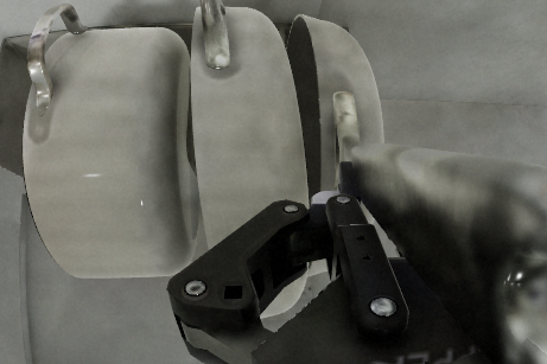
[request] Would the gripper have to move left or right to meet the cream pot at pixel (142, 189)? Format: JSON
[reply] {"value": "left"}
[request] How much more must the gripper move forward for its fingers to be level with the cream pot, in inches? Format: JSON
[reply] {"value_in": 2.0}
[request] Looking through the wrist camera, do I go up or down to face the cream pot head-on? Format: JSON
[reply] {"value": "down"}
